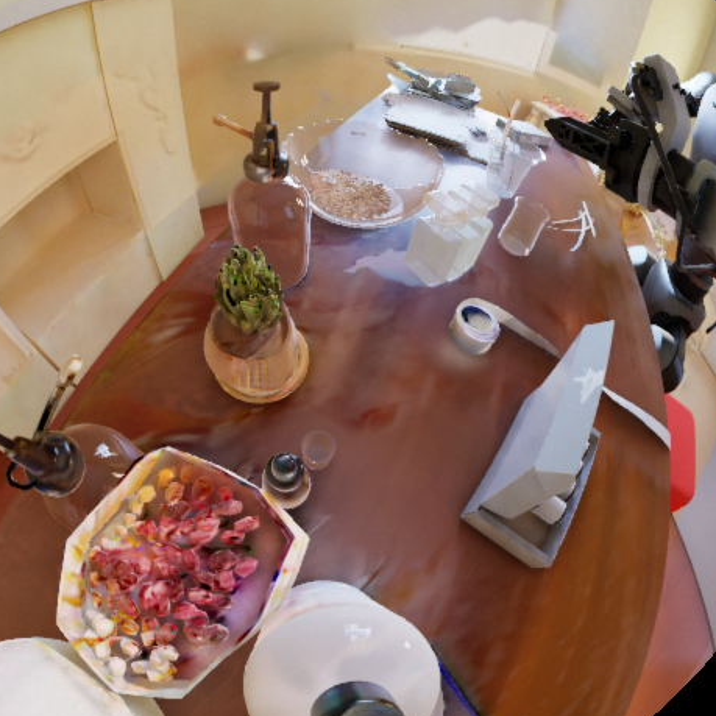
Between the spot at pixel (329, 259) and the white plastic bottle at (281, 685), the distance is 14 inches.
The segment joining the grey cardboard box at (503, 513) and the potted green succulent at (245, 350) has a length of 8 inches.
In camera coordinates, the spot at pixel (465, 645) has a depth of 8 inches.
